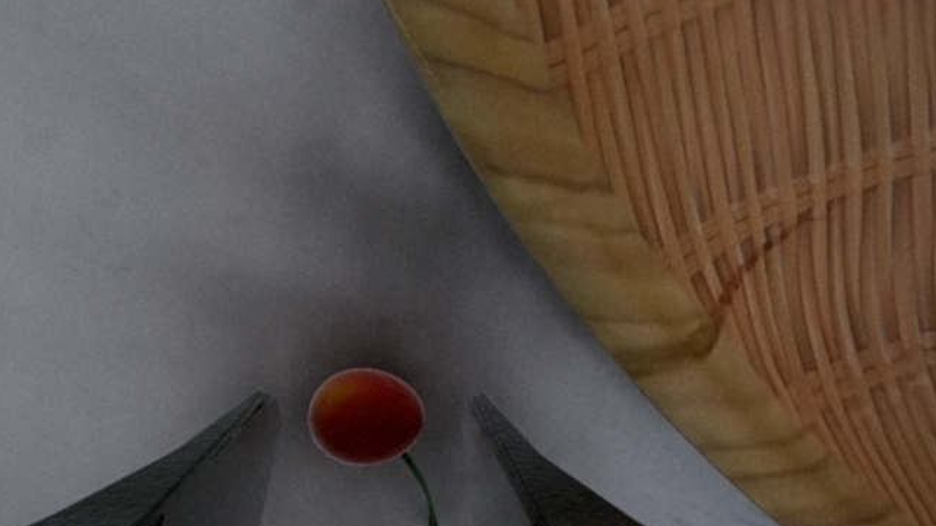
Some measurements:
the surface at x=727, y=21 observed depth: 11.1 cm
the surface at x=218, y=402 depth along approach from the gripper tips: 0.9 cm
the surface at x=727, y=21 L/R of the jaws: Right
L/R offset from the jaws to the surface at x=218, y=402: Left: 3.5 cm
